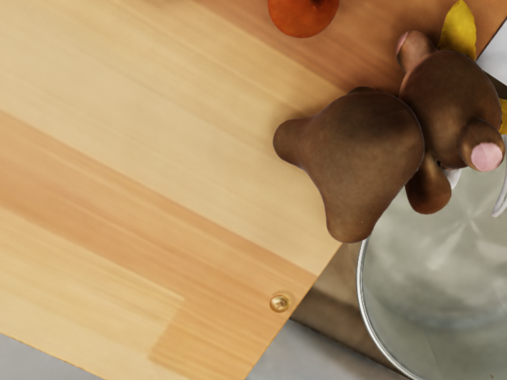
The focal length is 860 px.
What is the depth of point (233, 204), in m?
0.288
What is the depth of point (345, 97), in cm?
24.8
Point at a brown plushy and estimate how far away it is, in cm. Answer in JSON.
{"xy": [436, 90], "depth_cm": 24.0}
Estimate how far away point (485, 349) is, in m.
0.403
